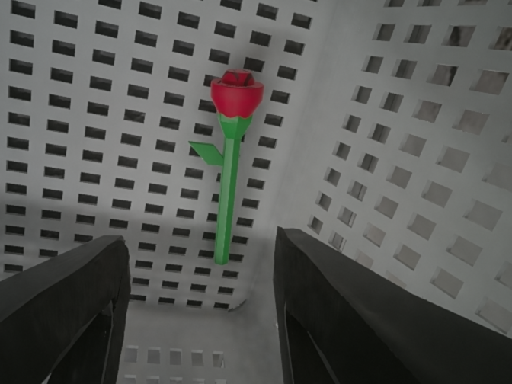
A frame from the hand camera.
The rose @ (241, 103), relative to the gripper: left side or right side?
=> Right.
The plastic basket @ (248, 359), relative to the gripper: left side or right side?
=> Right.
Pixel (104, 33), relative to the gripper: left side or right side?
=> Left.
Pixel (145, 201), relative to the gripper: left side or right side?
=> Left.
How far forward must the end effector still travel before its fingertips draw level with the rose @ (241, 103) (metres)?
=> Roughly 0.067 m.
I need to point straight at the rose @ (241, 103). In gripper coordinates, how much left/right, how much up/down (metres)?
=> Right 0.013 m, then up 0.017 m.
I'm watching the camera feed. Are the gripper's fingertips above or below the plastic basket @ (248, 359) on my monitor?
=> Above.
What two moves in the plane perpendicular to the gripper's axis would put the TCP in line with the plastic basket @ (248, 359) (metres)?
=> Right 0.020 m, then down 0.102 m.
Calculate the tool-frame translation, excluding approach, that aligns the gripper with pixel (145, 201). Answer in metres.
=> Left 0.026 m, then down 0.029 m.
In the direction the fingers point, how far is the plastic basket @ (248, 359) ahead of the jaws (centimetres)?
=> Roughly 6.2 cm.
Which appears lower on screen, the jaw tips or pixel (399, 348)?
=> Pixel (399, 348).
